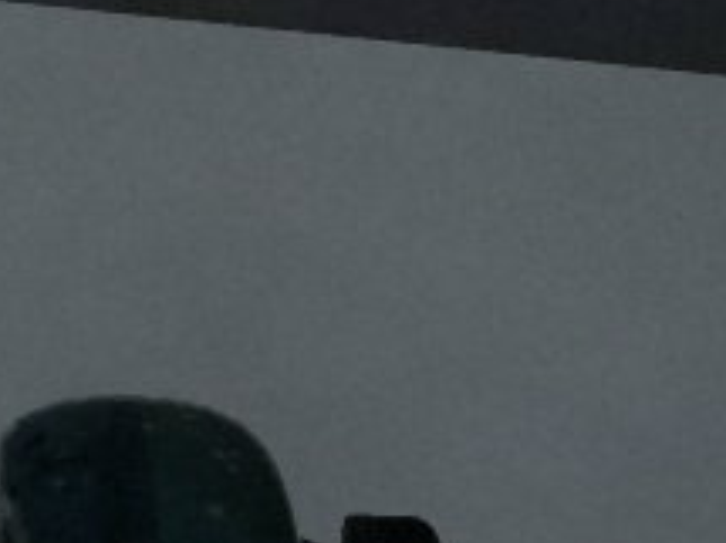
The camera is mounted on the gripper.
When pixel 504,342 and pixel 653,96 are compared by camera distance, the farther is pixel 653,96.
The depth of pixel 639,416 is 32.5cm.
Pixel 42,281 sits 33.5cm from the camera.
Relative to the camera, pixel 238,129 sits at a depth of 37.1cm.
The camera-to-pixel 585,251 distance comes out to 35.5cm.
